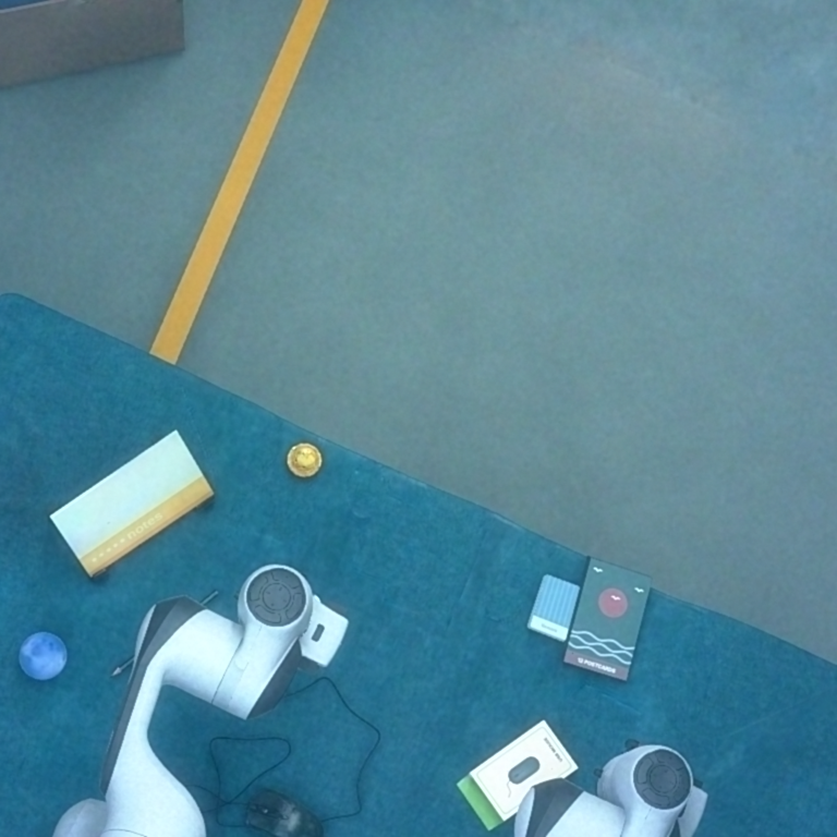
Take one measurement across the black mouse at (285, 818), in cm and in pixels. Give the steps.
True size ≈ 11.4 cm
Edges: (247, 803), (323, 833)
Size in pixels = √((323 − 247)² + (833 − 803)²) = 82 px
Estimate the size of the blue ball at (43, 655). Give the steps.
True size ≈ 6.6 cm
Edges: (43, 632), (43, 679)
Size in pixels = 679 − 632 = 47 px
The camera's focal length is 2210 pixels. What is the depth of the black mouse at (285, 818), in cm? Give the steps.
Depth = focal length × true size / size in pixels = 2210 × 11.4 / 82 = 307.2 cm
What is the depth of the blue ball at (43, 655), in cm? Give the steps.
Depth = focal length × true size / size in pixels = 2210 × 6.6 / 47 = 310.3 cm
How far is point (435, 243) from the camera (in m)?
4.083
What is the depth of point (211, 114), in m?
4.100
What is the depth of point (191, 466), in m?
3.120
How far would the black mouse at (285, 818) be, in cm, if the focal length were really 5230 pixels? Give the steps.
Depth = focal length × true size / size in pixels = 5230 × 11.4 / 82 = 727.1 cm
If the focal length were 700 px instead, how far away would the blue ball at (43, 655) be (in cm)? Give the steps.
Depth = focal length × true size / size in pixels = 700 × 6.6 / 47 = 98.3 cm
